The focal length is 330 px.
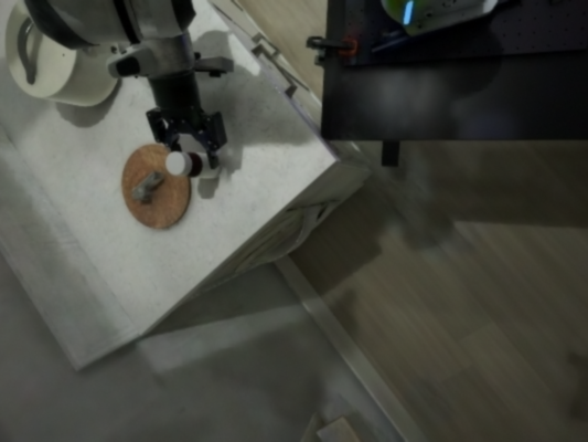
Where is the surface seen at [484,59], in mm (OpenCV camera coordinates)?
(382, -323, 641)

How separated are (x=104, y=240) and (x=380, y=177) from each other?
3.630 feet

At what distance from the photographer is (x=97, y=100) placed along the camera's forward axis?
75.2 centimetres

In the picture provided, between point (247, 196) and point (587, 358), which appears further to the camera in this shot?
point (587, 358)

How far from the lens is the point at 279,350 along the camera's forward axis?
3.900ft

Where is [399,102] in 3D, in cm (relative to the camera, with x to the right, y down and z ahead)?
(23.1, -25.7, 70.6)

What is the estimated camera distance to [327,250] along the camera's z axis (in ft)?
5.32

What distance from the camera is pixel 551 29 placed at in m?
0.59

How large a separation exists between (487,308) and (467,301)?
0.272 ft

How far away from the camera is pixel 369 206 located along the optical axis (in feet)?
4.99

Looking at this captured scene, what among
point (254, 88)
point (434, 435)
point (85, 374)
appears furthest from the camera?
point (434, 435)

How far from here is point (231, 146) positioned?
26.61 inches

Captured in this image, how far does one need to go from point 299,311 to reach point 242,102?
102.8 cm

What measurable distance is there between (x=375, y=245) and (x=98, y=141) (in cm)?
115.4

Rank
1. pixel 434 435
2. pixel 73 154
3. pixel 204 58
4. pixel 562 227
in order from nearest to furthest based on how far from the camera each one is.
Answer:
1. pixel 204 58
2. pixel 73 154
3. pixel 562 227
4. pixel 434 435

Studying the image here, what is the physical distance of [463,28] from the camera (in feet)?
2.10

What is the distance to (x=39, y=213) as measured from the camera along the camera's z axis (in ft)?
2.75

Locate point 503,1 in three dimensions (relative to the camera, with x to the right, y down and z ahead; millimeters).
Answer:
(388, -405, 593)

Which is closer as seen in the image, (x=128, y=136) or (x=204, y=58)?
(x=204, y=58)

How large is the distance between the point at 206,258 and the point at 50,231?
41.5 cm

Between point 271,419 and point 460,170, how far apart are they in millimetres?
1171

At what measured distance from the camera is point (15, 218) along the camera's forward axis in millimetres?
789

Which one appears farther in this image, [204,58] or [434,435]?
[434,435]
